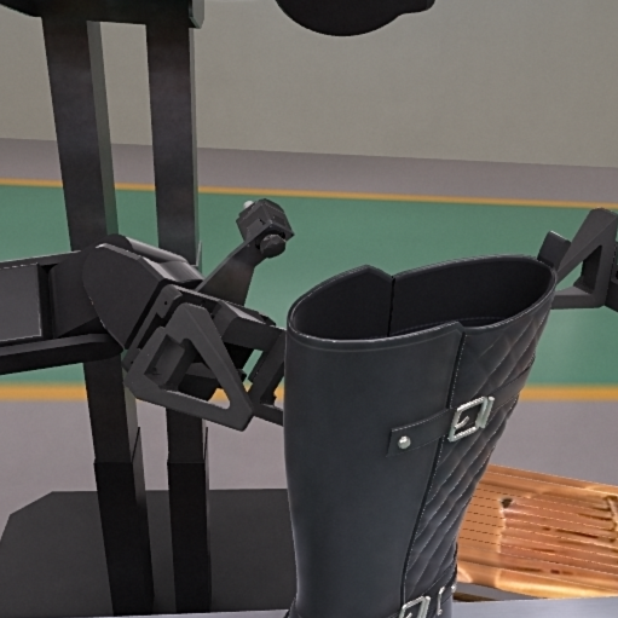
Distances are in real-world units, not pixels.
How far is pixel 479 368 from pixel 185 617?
34.8cm

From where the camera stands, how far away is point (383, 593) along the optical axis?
1.309ft

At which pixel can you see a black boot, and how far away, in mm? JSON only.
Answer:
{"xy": [422, 368], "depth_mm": 304}

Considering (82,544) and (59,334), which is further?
(82,544)

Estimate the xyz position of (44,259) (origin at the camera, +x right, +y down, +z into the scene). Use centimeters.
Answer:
(-20.2, -3.6, 57.5)

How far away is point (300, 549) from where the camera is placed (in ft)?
1.202

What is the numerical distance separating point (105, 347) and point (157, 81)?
30.9 centimetres

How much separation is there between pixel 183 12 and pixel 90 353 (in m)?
0.349

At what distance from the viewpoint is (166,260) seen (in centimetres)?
54.6

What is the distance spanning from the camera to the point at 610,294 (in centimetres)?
48.9

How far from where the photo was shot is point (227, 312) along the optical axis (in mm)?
483

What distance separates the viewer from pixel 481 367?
0.328 m

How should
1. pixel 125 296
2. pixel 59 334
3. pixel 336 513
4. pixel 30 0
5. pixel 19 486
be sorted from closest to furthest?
pixel 336 513 → pixel 125 296 → pixel 59 334 → pixel 30 0 → pixel 19 486

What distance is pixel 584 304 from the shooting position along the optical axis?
1.574 ft

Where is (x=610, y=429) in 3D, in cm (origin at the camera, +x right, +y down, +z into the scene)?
(89.1, 36.0, 209.0)

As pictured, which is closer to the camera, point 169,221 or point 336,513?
point 336,513

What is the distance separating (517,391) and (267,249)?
0.190 meters

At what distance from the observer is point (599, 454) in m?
1.984
